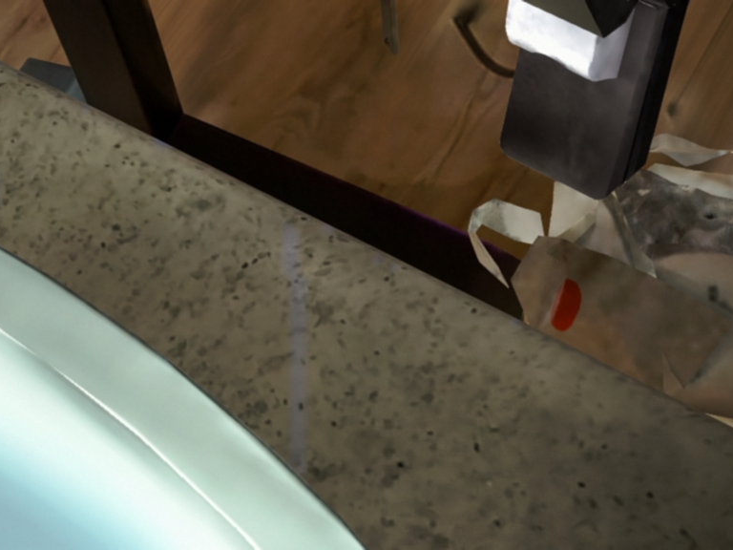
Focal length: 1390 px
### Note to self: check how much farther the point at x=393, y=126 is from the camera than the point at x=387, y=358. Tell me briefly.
It's 1.07 metres farther away.

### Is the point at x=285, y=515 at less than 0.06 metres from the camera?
no

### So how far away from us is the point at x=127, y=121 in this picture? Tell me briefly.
Approximately 1.44 metres.

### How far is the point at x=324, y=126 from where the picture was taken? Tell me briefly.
Around 1.63 metres.

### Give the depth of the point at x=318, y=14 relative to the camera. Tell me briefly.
1.71 metres or so.

